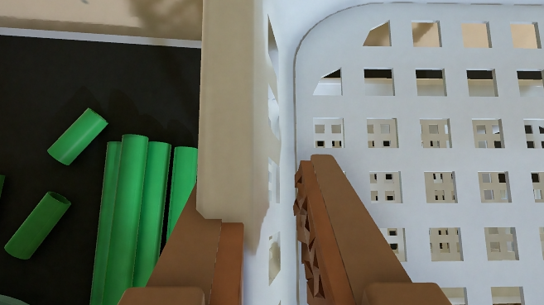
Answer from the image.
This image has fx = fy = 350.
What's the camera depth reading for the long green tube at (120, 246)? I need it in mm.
392
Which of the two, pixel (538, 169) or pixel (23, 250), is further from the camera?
pixel (23, 250)
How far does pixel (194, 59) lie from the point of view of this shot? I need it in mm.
485
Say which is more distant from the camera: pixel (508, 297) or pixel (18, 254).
pixel (18, 254)
